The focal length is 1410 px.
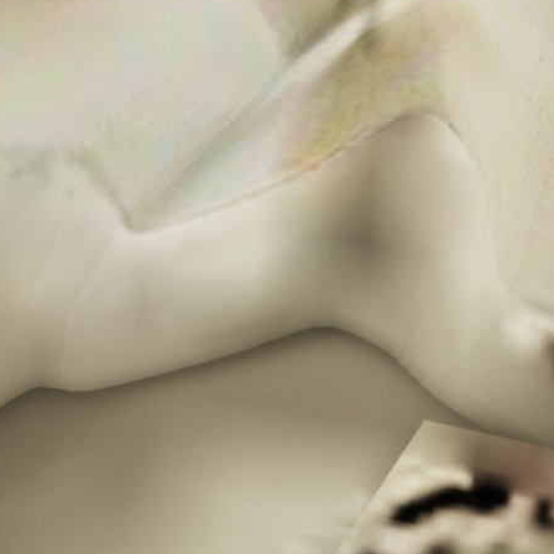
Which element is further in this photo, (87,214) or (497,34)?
(497,34)

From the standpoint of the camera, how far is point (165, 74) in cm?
17.1

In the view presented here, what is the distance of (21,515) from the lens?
173 millimetres

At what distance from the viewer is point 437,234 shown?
16.6 centimetres

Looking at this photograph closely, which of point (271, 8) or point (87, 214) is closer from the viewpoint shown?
point (87, 214)

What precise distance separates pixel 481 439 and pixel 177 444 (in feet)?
0.12

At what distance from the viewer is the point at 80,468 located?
176 mm

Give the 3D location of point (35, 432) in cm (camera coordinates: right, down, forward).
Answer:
(-3.1, 2.0, 17.9)

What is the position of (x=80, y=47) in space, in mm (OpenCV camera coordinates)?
(-23, -27, 161)

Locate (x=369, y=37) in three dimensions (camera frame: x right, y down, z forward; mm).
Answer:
(12, -32, 190)

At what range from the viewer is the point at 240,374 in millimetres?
181

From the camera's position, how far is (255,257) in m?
0.17

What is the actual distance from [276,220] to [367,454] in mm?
31

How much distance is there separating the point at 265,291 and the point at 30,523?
4.1cm

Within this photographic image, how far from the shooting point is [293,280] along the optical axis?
174mm

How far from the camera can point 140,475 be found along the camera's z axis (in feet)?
0.57

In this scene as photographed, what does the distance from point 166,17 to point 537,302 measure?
56mm

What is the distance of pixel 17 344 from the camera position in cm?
17.3

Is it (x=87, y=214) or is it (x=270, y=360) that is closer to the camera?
(x=87, y=214)

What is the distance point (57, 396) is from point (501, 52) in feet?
0.24
